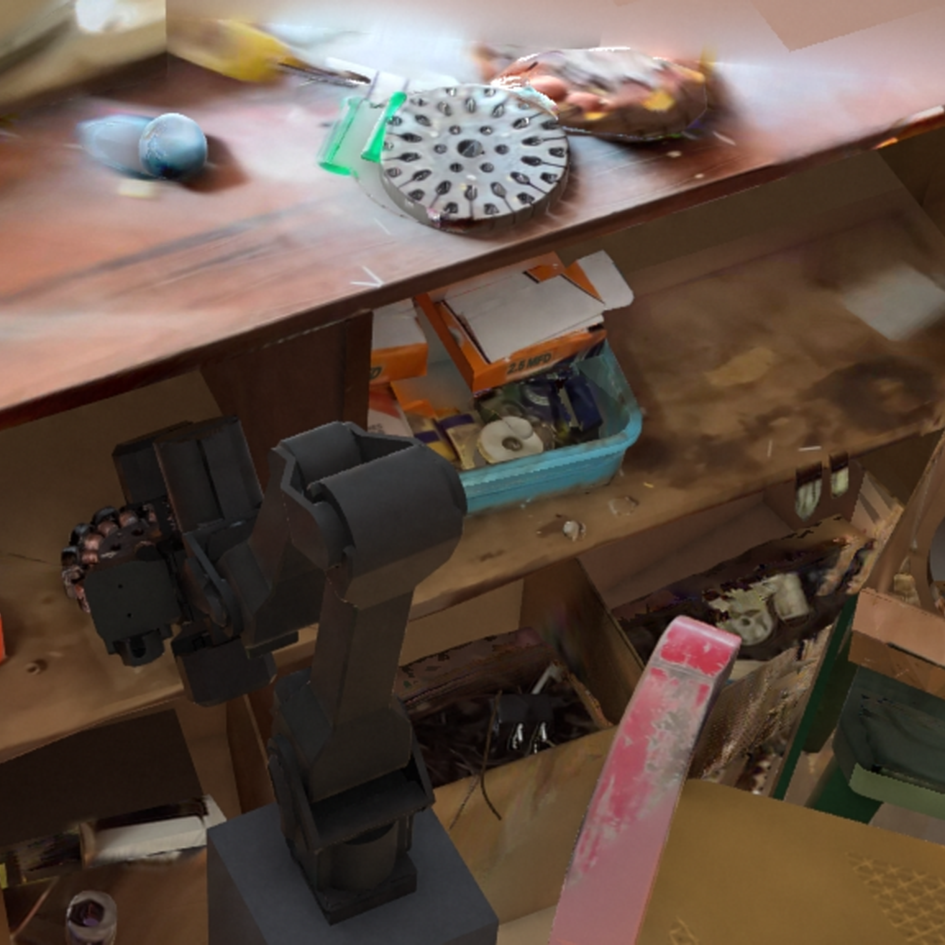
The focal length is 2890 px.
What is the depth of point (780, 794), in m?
2.120
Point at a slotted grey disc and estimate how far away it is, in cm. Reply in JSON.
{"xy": [478, 200], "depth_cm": 181.8}
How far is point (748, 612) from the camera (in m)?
2.438
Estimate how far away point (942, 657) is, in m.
1.870
